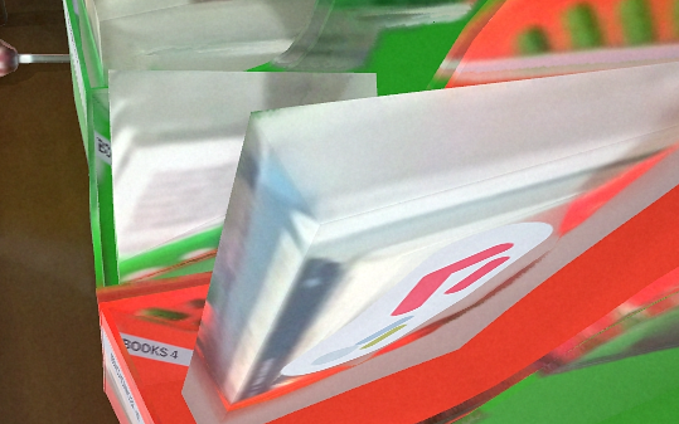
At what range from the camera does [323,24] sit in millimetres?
308

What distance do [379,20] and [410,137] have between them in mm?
154

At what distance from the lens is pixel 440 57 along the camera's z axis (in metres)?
0.342

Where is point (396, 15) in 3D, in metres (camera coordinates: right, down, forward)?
(0.024, -0.084, 0.311)

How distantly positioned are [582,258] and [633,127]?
14.3 cm

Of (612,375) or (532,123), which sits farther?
(612,375)

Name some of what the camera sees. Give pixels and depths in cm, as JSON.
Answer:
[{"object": "white book", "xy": [357, 266], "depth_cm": 19.0}]

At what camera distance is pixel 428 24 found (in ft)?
1.050

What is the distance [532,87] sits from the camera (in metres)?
0.189

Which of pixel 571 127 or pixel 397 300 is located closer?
pixel 571 127

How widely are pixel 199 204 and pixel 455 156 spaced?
0.131 m

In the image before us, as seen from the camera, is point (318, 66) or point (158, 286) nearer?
point (158, 286)

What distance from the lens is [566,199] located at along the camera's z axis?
21.8cm

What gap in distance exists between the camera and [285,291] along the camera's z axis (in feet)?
0.617

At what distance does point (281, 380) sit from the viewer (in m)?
0.290

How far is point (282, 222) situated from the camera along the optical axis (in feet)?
0.566

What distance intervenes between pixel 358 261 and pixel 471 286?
0.374ft

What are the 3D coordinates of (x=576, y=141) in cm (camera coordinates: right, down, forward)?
(6.0, -1.8, 18.4)
